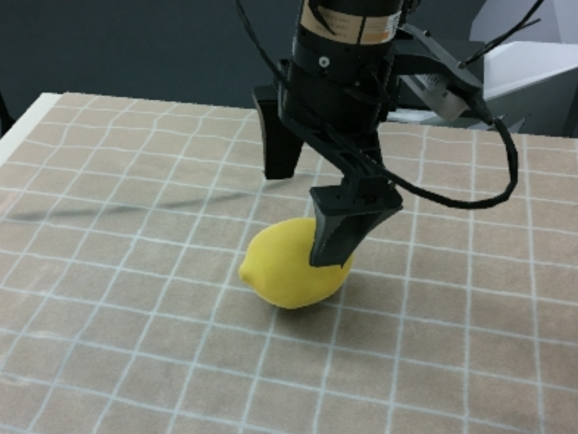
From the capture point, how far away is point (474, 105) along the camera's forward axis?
0.39 meters

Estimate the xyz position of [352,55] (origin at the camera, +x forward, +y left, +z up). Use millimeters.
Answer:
(356, -35, 90)

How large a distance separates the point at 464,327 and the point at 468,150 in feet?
0.72

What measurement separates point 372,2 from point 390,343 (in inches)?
9.76

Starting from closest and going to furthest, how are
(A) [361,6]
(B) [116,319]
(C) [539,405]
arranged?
1. (A) [361,6]
2. (C) [539,405]
3. (B) [116,319]

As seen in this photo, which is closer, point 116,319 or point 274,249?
point 274,249

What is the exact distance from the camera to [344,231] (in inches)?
16.00

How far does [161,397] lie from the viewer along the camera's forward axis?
1.448 feet

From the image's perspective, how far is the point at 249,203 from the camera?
587mm

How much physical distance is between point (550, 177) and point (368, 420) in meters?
0.31

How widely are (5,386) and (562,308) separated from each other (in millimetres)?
419

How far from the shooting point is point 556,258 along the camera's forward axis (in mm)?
531

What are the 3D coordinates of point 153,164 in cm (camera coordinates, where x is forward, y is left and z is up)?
(63.7, 13.8, 5.4)

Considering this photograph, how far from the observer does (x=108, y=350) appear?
0.47 meters

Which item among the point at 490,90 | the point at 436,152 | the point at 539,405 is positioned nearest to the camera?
the point at 539,405

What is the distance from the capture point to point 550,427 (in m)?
0.42

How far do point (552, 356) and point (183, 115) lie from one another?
1.444 ft

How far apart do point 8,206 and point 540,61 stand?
61.8cm

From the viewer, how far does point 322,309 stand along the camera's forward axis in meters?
0.50

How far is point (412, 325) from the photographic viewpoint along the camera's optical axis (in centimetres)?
48.4

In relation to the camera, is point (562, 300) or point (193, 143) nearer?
point (562, 300)

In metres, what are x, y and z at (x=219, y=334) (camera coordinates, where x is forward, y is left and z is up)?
(0.480, 0.053, -0.090)

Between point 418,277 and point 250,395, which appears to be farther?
point 418,277
